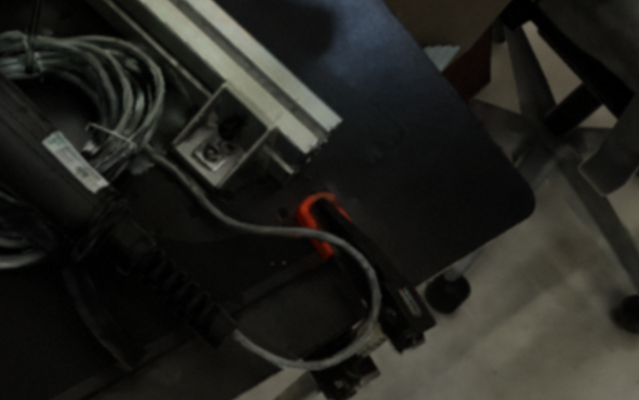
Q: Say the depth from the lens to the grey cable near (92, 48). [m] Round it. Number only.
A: 0.5
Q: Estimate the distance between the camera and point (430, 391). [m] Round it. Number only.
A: 1.3
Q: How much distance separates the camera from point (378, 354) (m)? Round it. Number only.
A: 1.3
